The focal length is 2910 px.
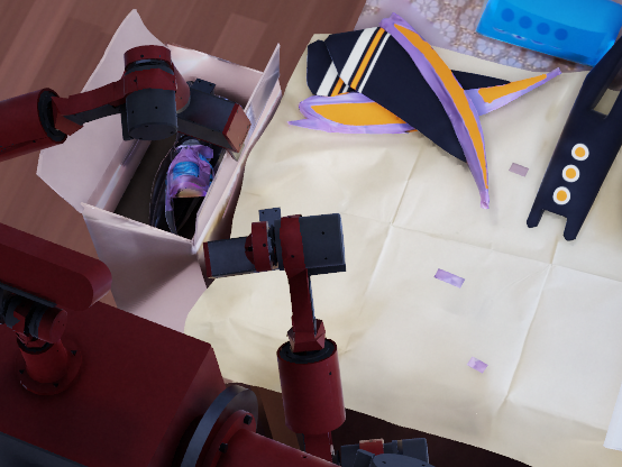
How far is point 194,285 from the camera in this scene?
12.845 ft

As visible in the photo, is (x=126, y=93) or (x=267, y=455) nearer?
(x=267, y=455)

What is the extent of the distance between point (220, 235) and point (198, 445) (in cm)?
86.9

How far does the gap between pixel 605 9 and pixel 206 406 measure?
1.036m

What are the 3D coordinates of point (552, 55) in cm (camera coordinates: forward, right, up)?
(390.3, 32.5, 23.9)

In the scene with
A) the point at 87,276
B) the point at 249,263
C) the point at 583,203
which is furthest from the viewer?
the point at 583,203

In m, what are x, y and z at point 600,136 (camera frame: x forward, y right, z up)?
(3.798, 0.378, 0.127)

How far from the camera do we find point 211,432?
10.037ft

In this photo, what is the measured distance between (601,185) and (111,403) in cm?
96.2

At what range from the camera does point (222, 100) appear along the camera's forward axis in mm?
3636

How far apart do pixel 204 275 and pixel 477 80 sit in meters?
0.448

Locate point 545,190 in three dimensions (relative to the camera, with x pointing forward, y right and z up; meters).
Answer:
(3.780, 0.304, 0.056)

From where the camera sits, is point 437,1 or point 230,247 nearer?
point 230,247

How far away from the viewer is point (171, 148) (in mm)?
3979

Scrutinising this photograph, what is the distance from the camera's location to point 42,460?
3.080 metres

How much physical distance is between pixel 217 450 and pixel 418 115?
90.8 centimetres

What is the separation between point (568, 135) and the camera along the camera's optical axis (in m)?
3.803

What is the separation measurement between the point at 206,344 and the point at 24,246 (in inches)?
9.70

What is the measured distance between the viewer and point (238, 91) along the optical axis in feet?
13.065

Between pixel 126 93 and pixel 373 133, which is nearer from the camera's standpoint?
pixel 126 93

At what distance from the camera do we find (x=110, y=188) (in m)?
3.926

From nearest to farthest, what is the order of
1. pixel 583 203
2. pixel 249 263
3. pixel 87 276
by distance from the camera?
pixel 87 276 < pixel 249 263 < pixel 583 203

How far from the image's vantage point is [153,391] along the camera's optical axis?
3071mm
